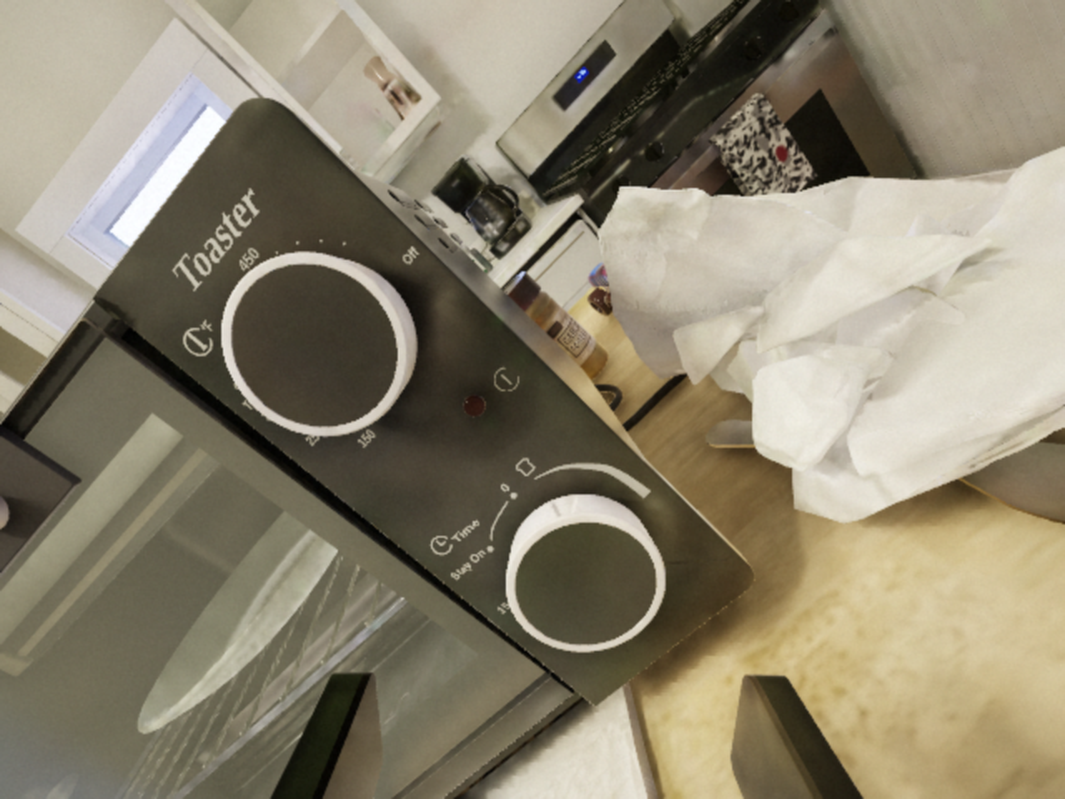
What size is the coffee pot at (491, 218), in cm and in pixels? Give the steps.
Real span ~ 18.3 cm
Opposite edges: (475, 229), (514, 190)
Span in the image = sqrt((514 - 475)**2 + (229 - 190)**2) = 55 px
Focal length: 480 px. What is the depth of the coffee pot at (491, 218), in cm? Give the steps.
Distance = focal length * real span / span in the image = 480 * 18.3 / 55 = 159.7 cm
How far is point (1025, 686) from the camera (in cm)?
10.7
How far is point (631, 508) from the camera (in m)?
0.14
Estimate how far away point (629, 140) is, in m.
1.26
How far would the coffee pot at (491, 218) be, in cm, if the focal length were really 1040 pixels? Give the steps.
Distance = focal length * real span / span in the image = 1040 * 18.3 / 55 = 346.0 cm
